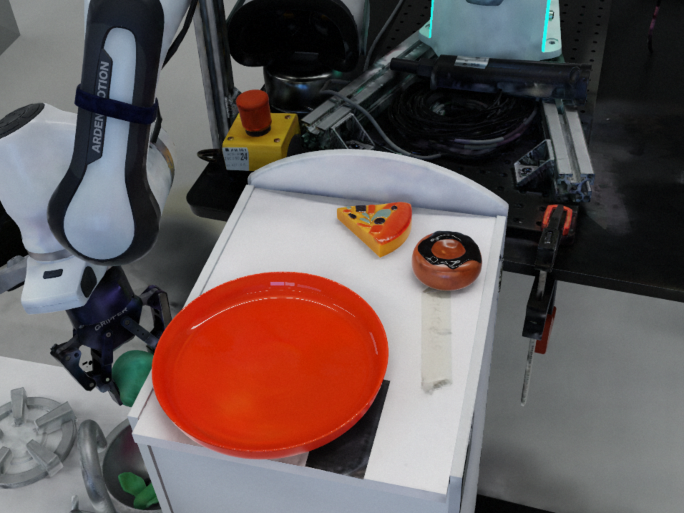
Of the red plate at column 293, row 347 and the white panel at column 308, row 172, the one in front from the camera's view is the red plate.
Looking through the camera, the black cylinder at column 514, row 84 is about 1047 mm away.
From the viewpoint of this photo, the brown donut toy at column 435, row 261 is 734 mm away.
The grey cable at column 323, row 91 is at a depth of 1072 mm.
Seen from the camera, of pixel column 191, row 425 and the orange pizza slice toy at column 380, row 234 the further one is the orange pizza slice toy at column 380, row 234.
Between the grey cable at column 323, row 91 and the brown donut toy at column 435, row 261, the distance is 409 mm.
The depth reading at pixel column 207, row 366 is 691 mm.
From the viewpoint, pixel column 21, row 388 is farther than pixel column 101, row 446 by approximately 159 mm.
